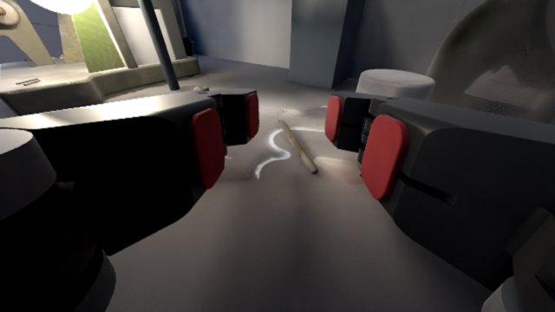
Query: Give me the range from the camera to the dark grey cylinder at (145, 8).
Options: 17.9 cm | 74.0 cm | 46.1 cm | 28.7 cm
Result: 28.7 cm
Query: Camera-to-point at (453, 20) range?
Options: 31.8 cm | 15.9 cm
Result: 31.8 cm
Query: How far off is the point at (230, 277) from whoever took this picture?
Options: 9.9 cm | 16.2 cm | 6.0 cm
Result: 9.9 cm
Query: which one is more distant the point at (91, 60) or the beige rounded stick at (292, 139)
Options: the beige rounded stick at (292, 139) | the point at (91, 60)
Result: the point at (91, 60)
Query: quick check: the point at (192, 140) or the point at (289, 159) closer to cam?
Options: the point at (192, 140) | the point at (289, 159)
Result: the point at (192, 140)
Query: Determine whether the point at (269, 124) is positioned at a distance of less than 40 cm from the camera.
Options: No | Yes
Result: Yes
